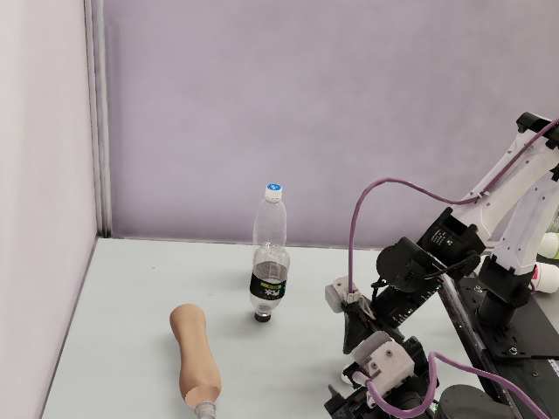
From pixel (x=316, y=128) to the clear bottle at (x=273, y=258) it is 35.6 cm.
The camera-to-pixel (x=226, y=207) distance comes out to 132.9 cm.
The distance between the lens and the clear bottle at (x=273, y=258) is 101.1 cm.
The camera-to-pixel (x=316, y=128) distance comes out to 124.8 cm.
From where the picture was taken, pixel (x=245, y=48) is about 114.6 cm away.
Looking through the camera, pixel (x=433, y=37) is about 117.0 cm away.
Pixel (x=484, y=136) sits 129.6 cm from the camera.
